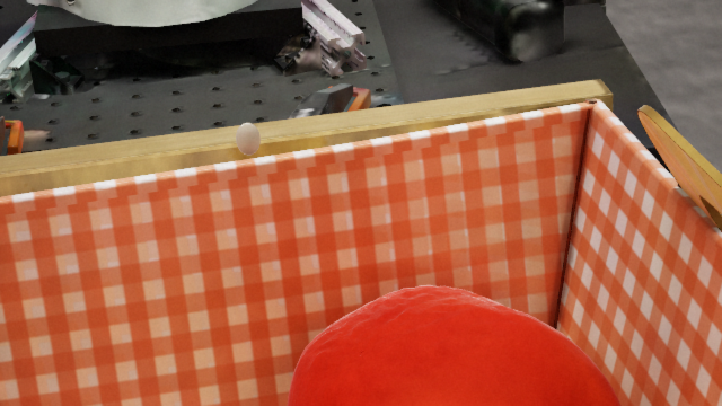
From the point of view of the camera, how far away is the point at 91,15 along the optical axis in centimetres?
99.4

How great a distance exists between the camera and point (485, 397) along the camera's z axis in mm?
350

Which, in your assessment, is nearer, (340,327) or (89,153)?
(340,327)

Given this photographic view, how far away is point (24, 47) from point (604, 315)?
0.674 metres

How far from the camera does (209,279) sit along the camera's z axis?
0.416 m

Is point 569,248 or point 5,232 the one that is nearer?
point 5,232

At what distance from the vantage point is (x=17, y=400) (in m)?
0.414

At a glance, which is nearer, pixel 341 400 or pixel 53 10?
pixel 341 400

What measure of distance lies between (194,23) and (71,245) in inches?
23.71

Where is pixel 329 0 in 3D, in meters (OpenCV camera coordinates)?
(-0.022, -0.144, 1.107)

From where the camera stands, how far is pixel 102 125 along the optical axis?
0.949 meters

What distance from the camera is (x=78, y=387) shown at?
0.417 metres

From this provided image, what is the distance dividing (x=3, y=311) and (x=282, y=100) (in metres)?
0.568

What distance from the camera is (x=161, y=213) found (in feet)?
1.338

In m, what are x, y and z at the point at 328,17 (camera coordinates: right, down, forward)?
(-0.021, -0.121, 1.017)

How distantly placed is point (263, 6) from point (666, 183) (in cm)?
64.0

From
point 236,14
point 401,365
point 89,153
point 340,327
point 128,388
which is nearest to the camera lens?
point 401,365

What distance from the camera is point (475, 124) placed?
42.1 cm

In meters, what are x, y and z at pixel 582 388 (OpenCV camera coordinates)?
(0.052, 0.043, 0.362)

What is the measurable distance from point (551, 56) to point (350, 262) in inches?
24.82

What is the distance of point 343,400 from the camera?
1.168 feet

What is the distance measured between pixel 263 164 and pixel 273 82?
58.4 cm

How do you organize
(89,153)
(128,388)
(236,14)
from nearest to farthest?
1. (128,388)
2. (89,153)
3. (236,14)
